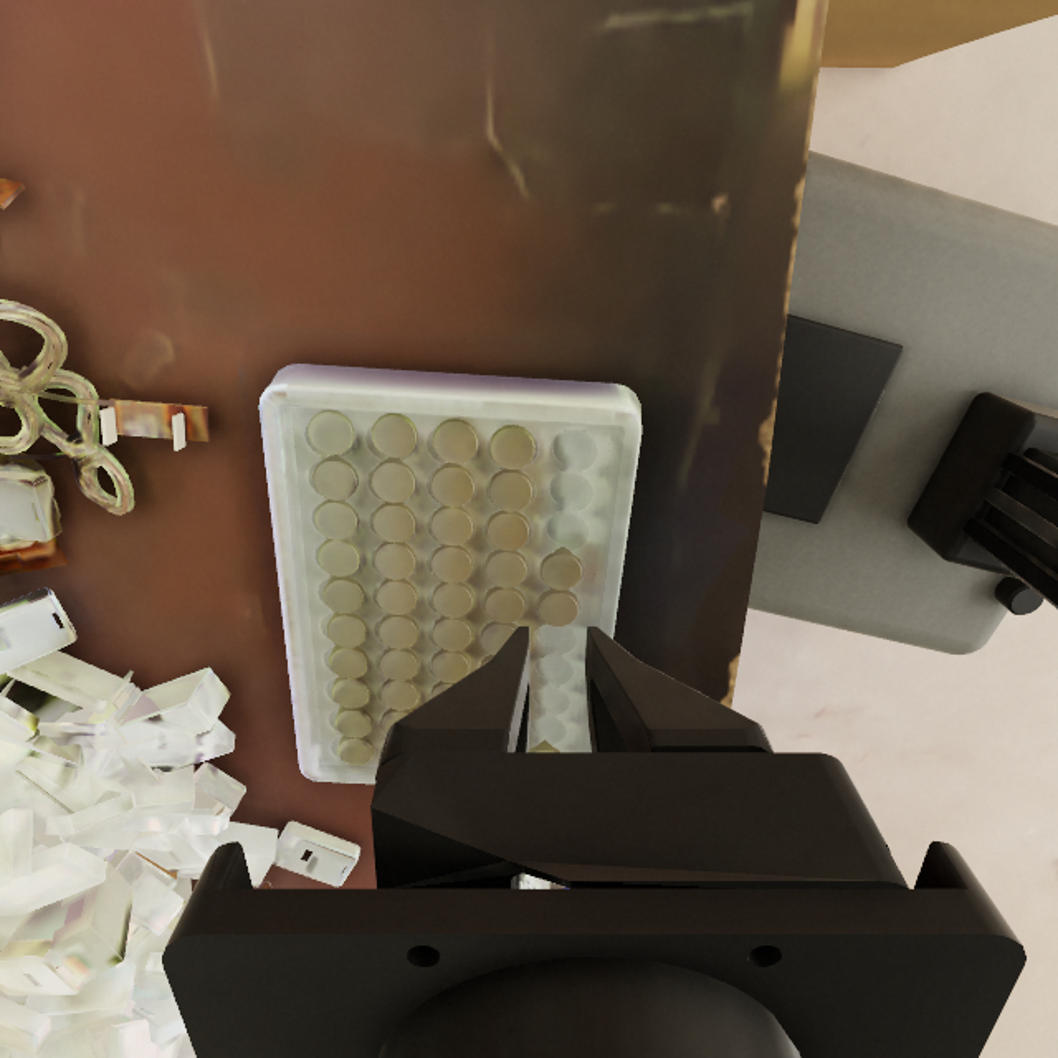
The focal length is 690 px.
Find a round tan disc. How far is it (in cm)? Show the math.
Location: (552, 612)
Edge pixels: (537, 607), (578, 607)
Span in pixels = 578 - 537 = 41 px
True span: about 1.1 cm
Depth = focal length * true span / span in pixels = 690 * 1.1 / 41 = 18.5 cm
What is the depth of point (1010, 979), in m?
0.083
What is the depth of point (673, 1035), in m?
0.075
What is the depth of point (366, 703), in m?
0.211
